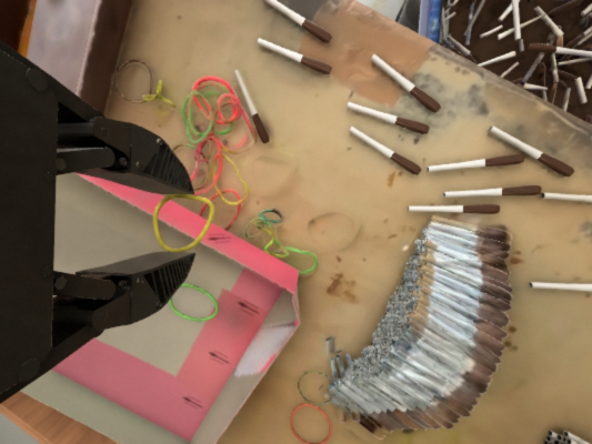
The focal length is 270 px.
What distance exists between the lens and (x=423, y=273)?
8.26 inches

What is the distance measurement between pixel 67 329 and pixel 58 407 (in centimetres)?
27.7

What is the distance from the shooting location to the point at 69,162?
84 millimetres

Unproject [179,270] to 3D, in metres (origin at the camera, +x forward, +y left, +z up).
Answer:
(0.153, 0.069, -0.028)

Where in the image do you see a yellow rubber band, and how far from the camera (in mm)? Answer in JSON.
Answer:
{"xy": [199, 199], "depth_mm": 172}

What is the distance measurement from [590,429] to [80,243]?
1.556 feet

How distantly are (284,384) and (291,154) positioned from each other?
22.8cm

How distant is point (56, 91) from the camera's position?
82mm

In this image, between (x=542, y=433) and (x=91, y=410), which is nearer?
(x=542, y=433)

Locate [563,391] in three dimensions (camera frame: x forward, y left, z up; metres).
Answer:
(0.243, -0.221, -0.141)

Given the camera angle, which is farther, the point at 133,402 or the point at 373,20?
the point at 133,402

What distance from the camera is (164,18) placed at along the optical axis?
233 millimetres

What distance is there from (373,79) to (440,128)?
0.065m

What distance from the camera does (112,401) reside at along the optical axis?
290 mm

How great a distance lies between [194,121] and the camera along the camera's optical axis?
0.801 ft

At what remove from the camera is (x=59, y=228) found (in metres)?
0.241

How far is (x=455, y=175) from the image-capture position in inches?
8.94

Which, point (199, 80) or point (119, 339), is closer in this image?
point (199, 80)
